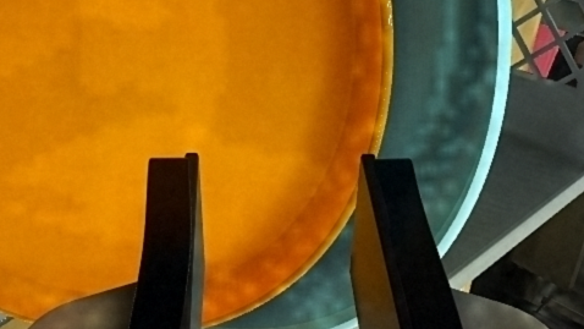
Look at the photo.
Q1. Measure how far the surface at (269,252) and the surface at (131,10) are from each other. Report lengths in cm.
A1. 6.3cm

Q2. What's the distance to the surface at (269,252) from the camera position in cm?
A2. 19.2cm

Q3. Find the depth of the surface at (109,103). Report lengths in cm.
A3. 18.4cm

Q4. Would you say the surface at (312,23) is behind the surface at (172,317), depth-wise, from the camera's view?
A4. yes

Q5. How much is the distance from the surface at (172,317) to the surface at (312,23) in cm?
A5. 8.5cm

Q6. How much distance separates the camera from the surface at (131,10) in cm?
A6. 16.9cm

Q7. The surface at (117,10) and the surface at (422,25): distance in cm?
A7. 6.1cm

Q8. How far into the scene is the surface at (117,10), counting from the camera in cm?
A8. 17.0cm

